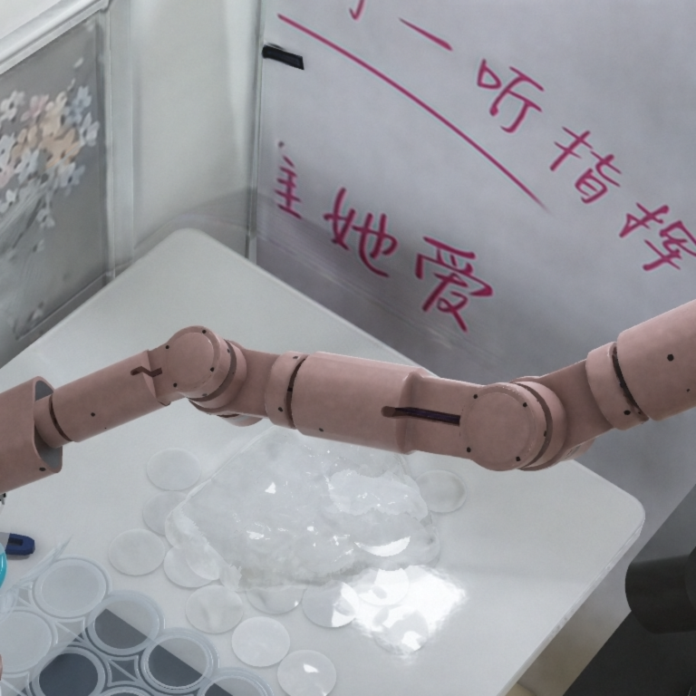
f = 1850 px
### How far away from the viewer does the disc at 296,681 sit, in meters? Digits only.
1.6

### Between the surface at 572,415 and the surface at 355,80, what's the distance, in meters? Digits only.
0.6

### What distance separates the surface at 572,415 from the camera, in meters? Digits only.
1.4

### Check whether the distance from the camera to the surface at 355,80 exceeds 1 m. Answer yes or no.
Yes.

